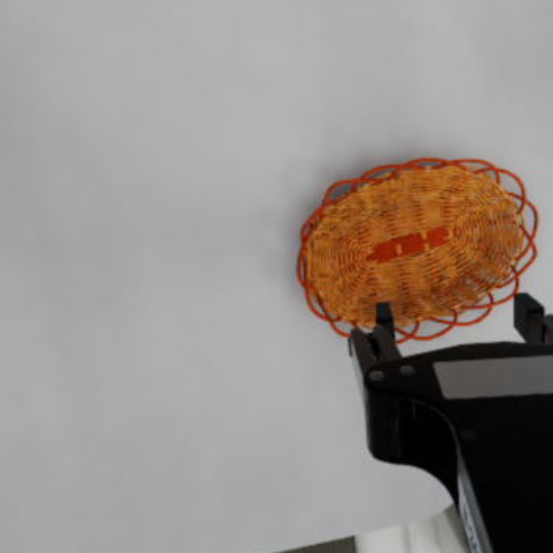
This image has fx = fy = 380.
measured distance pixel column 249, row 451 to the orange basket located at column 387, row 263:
0.178 metres
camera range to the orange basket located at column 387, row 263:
0.285 metres
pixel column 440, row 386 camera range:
0.112 metres
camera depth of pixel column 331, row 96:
0.269 metres
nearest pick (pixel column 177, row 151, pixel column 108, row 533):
Pixel column 177, row 151
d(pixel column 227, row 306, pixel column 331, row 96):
0.178 metres
